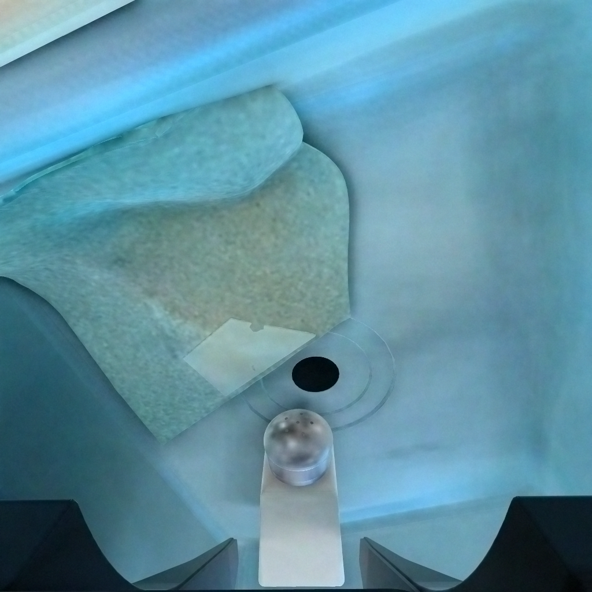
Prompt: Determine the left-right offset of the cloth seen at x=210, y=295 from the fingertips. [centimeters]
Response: 2.8 centimeters left, approximately.

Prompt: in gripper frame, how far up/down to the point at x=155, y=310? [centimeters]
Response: You'd move 8.6 centimeters up.

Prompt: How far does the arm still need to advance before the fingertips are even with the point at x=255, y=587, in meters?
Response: Around 0.035 meters forward.

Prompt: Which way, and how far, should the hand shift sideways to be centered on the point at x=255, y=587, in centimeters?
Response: Probably 2.1 centimeters left.

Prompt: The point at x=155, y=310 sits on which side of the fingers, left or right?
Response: Confirmed: left.

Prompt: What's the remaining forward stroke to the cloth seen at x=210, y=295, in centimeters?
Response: Roughly 1.3 centimeters.

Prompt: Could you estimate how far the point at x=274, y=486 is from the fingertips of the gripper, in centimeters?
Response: About 2.4 centimeters.

